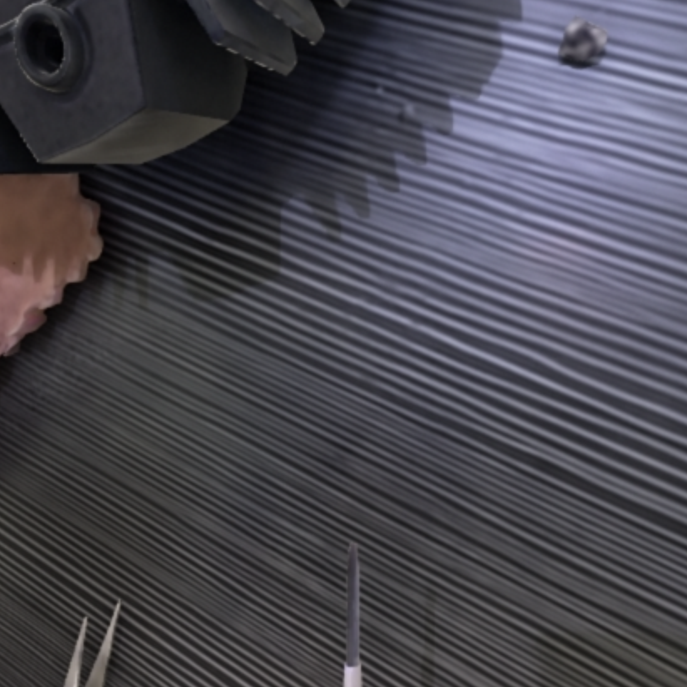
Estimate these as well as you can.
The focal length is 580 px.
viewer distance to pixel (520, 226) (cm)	12.1
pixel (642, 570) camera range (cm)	10.8
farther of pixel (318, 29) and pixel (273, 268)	pixel (273, 268)
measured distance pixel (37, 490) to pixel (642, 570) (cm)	16.1
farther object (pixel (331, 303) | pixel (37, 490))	pixel (37, 490)
